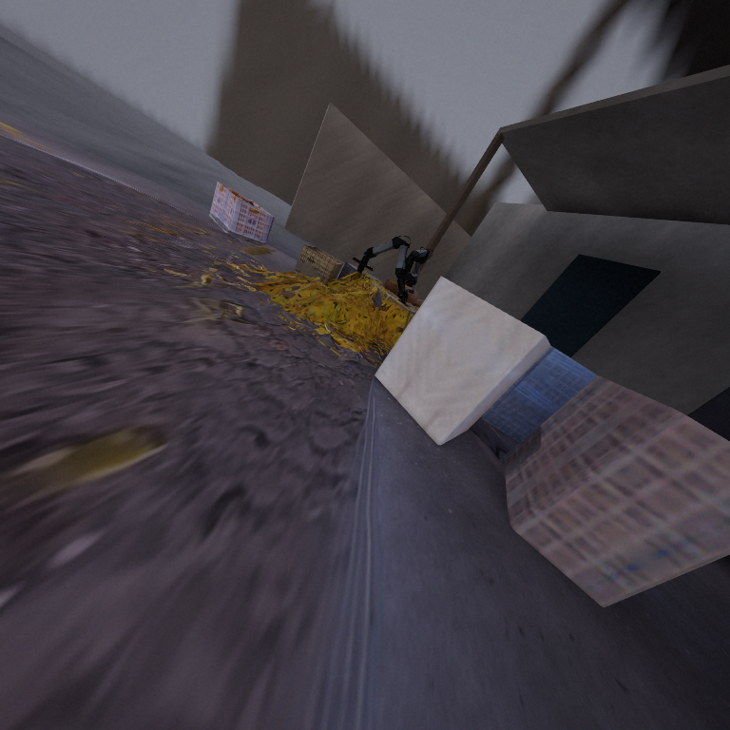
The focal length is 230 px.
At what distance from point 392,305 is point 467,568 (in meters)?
1.699

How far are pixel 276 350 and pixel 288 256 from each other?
1.995 meters

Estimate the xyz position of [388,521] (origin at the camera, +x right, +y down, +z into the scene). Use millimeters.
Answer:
(64, 431, 643)

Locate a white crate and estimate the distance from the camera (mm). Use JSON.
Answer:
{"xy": [228, 214], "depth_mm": 2042}

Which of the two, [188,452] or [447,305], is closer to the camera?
[188,452]

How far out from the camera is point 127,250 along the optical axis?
120.1 centimetres

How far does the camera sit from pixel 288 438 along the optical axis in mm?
722

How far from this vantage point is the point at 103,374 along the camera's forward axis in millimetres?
649

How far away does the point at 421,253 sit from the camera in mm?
2071

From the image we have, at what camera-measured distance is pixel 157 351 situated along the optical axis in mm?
779

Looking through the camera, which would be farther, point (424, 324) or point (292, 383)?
point (424, 324)

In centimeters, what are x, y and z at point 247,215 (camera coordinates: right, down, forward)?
(-104.3, -133.0, 207.4)

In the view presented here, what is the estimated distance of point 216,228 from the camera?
201.7 cm

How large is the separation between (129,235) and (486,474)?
2.225m

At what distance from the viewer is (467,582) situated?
23.61 inches

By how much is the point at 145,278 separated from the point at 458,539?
164.2 centimetres

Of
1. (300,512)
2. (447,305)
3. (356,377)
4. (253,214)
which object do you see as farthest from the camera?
(253,214)

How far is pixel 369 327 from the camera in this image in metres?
1.715
